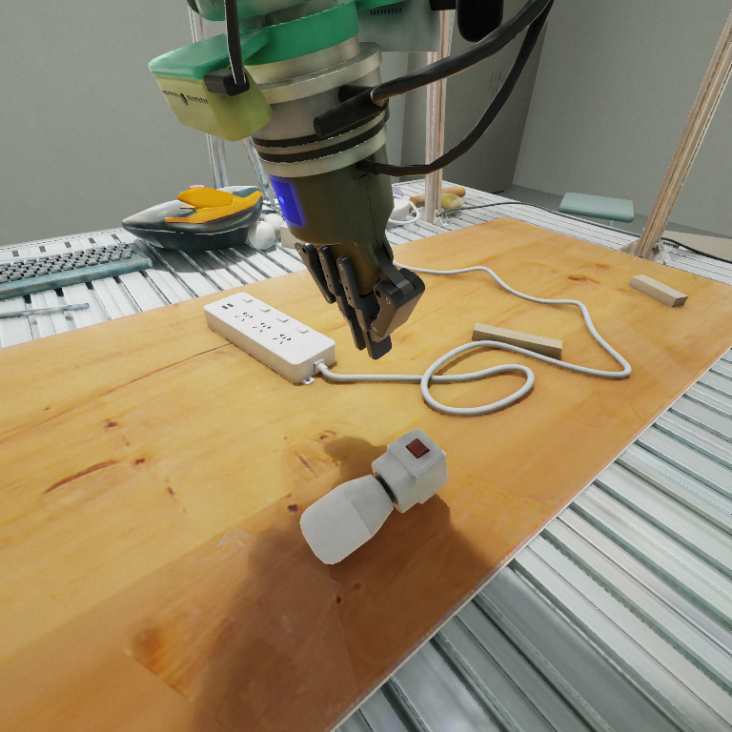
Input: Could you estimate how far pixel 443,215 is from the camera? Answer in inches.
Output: 41.4
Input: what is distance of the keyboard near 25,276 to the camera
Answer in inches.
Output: 27.2
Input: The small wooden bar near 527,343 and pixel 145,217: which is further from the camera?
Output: pixel 145,217
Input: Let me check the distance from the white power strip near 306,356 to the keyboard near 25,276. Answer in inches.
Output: 21.4
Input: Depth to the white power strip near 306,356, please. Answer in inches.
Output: 20.0
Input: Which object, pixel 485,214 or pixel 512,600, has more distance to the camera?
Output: pixel 485,214
